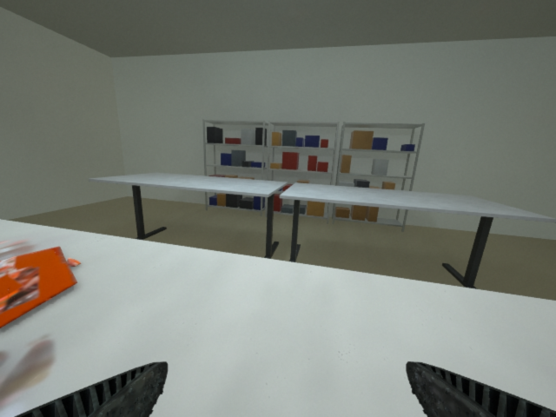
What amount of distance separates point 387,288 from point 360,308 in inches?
5.38

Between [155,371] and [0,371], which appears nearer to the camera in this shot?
[155,371]

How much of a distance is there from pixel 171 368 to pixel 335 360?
0.277 metres

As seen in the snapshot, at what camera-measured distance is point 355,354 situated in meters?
0.402

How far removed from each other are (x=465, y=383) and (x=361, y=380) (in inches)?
14.40

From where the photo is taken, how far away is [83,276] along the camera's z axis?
0.597m

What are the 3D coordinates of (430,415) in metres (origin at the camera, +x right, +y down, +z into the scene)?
(0.052, 0.071, 0.075)

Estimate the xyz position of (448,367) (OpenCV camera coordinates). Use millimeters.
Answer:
(299, 278, 385)

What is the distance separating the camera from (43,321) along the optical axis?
17.31 inches

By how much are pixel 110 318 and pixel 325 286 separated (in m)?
0.502

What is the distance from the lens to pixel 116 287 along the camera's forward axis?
0.560m

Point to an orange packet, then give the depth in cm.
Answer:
(66, 281), 55.0 cm

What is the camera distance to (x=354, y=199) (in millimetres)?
1912

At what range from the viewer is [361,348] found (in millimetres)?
413

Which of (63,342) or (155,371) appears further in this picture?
(63,342)

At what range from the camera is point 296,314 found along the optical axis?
0.496 m

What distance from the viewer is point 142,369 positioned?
7.9 centimetres

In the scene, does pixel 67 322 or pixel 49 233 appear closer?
pixel 67 322
